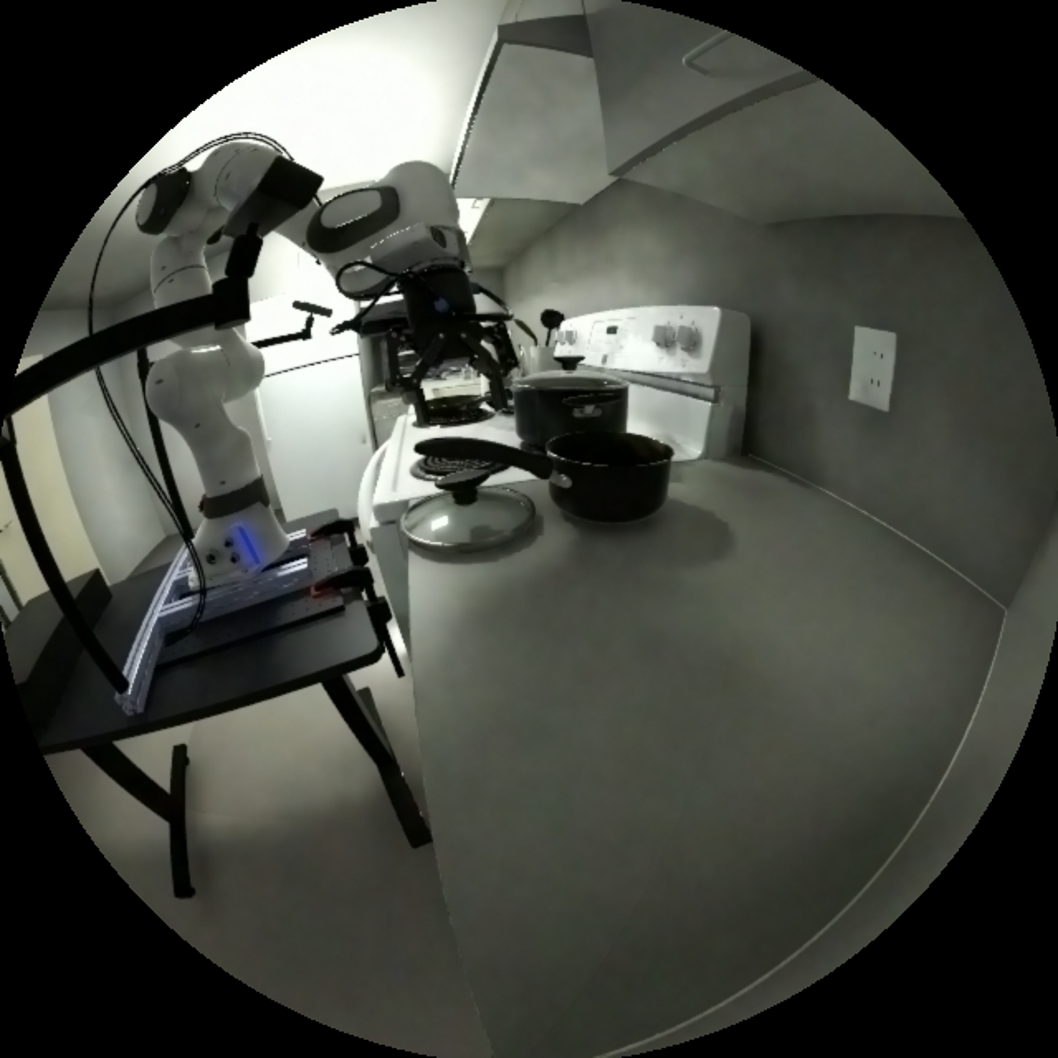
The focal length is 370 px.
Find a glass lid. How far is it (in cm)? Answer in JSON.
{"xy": [501, 519], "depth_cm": 37.9}
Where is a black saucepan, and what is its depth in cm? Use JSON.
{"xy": [604, 478], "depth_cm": 36.0}
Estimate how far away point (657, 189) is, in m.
0.602
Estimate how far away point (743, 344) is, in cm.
51.7
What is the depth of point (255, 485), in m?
0.498
